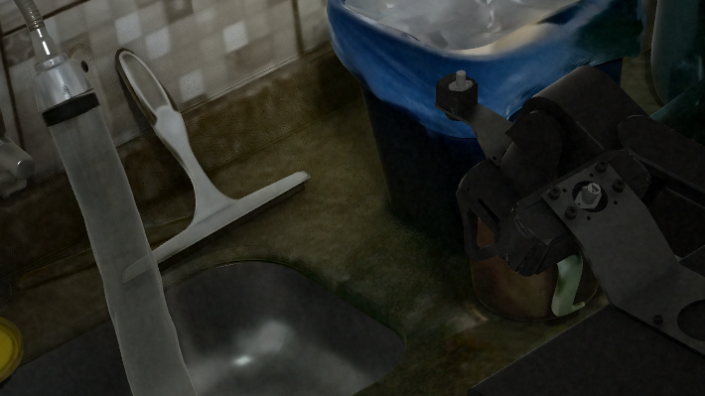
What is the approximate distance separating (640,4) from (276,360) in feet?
1.595

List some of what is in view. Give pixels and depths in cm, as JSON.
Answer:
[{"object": "flexible gooseneck tap", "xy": [66, 75], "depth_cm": 181.8}, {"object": "squeegee", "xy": [204, 224], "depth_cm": 212.3}]

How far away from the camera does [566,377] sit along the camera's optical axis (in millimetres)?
1195

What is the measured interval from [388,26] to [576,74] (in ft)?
1.016

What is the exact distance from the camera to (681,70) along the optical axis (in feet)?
7.175

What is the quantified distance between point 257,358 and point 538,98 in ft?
1.920

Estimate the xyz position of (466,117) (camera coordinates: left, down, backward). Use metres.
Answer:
(-0.090, -0.063, -1.793)

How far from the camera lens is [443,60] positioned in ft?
6.383

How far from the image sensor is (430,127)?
2001 millimetres

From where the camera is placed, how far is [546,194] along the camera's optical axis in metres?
1.255

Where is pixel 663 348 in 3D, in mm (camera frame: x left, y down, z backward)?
(-166, 80, -1208)

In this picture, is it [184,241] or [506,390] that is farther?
[184,241]

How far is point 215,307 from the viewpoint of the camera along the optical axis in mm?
2155

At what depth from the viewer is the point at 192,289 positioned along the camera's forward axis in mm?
2132

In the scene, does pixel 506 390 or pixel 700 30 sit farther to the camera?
pixel 700 30

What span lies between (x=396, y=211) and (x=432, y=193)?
8.2cm

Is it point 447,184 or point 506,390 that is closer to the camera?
point 506,390

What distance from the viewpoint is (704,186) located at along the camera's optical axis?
1.663m
